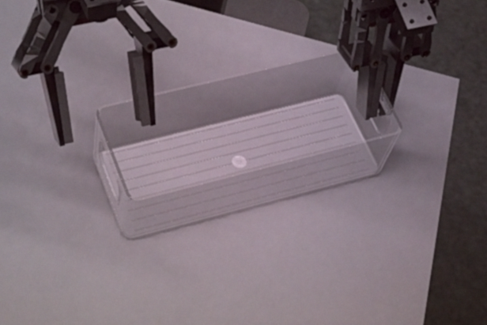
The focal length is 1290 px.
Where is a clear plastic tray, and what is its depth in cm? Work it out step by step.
Location: (186, 150)
Edge pixels: (230, 75), (264, 204)
Apparent size = √((264 − 230)² + (204 − 75)²) = 133 px
Physical size ≈ 11.8 cm
Distance = focal length × physical size / apparent size = 1290 × 11.8 / 133 = 114.5 cm
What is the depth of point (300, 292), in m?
1.109
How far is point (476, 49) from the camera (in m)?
2.144
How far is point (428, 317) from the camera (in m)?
1.849
